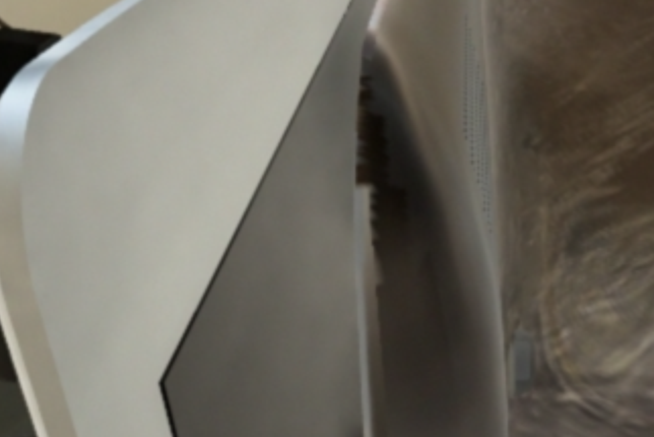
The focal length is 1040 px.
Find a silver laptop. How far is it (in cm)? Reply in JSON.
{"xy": [267, 385], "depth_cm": 12.9}
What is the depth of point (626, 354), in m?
0.178
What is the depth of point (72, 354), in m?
0.073
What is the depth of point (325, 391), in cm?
17.0
